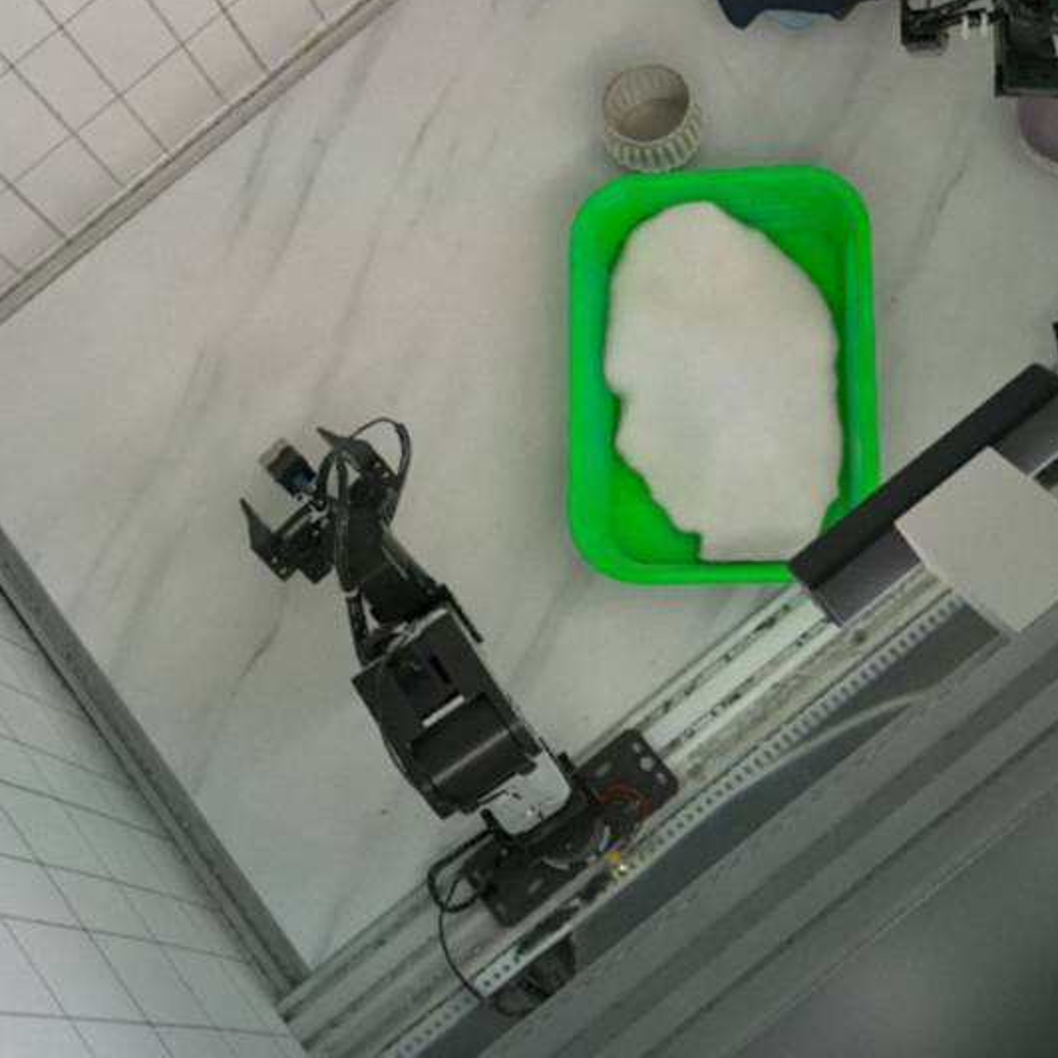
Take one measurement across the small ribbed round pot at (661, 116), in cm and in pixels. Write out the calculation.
True size ~ 9.6 cm
Edge pixels: (600, 118), (703, 118)
Size in the image = 703 - 600 = 103 px
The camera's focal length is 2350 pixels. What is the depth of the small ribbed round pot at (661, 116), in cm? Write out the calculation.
Distance from the camera = focal length * true size / size in the image = 2350 * 9.6 / 103 = 219.0 cm
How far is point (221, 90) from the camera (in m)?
2.367
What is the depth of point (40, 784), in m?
1.912
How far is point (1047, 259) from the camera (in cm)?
210.8
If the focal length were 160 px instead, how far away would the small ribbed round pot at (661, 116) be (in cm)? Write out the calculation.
Distance from the camera = focal length * true size / size in the image = 160 * 9.6 / 103 = 14.9 cm
